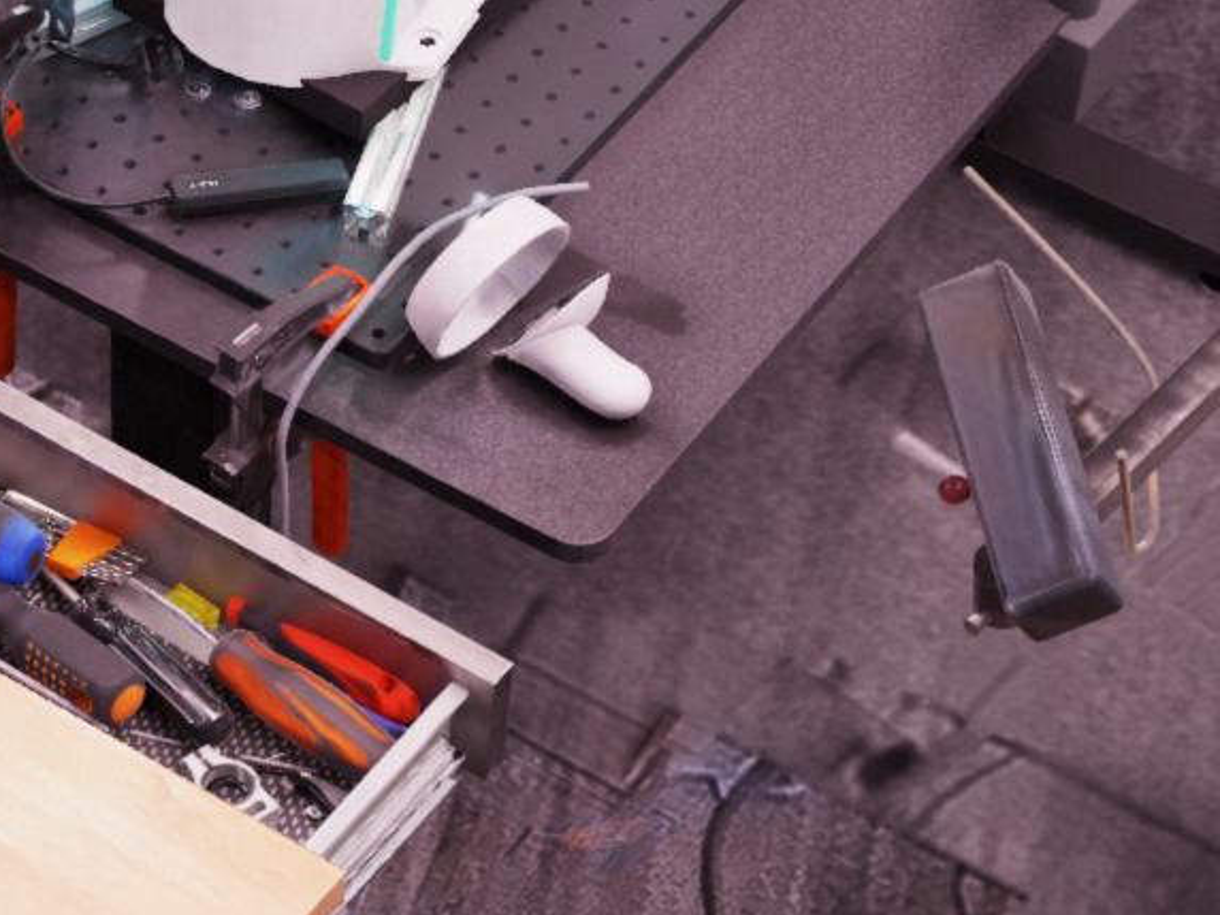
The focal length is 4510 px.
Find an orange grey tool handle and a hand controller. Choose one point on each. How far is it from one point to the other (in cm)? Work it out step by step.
Orange grey tool handle: pixel (276, 689), depth ≈ 213.6 cm
Hand controller: pixel (470, 289), depth ≈ 225.7 cm
Gap in the image plane ≈ 21.6 cm
Depth gap = 225.7 − 213.6 = 12.1 cm
Distance = √(gap in the image plane² + depth gap²) = √(21.6² + 12.1²) = 24.8 cm
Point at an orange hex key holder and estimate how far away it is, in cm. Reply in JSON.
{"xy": [90, 544], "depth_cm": 221.1}
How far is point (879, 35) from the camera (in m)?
2.509
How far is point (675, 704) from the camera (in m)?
3.163
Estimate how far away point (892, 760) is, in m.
3.137
